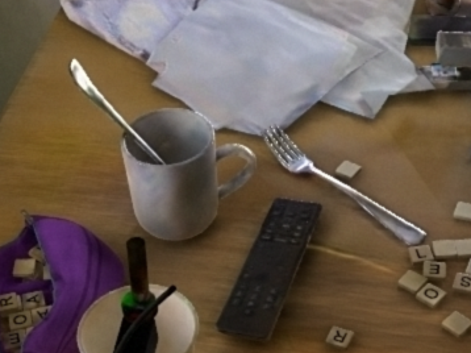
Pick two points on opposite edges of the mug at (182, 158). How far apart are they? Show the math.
Physical size: about 10.9 cm
Edges: (135, 214), (211, 125)
Size in the image = sqrt((211 - 135)^2 + (214 - 125)^2) = 117 px
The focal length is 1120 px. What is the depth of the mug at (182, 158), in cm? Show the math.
Depth = focal length * physical size / size in the image = 1120 * 10.9 / 117 = 104.3 cm
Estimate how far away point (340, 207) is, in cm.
104.6
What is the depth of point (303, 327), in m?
0.946
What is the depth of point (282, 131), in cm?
110.7
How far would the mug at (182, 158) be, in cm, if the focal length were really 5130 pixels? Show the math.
Depth = focal length * physical size / size in the image = 5130 * 10.9 / 117 = 477.9 cm
